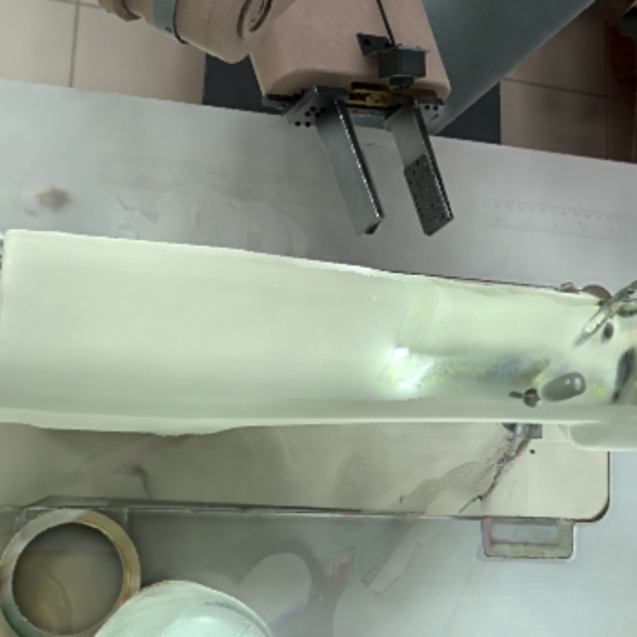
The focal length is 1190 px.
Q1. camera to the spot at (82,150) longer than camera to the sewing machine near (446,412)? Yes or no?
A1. yes

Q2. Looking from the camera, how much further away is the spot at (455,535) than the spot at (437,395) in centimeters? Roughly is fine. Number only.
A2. 21

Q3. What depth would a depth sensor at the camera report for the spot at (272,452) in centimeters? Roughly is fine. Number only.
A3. 86

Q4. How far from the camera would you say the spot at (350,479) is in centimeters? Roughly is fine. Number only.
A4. 87

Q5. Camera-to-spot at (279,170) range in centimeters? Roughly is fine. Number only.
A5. 90

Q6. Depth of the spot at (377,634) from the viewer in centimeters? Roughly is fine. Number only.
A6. 86

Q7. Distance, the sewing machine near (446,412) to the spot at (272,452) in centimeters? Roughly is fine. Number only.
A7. 21

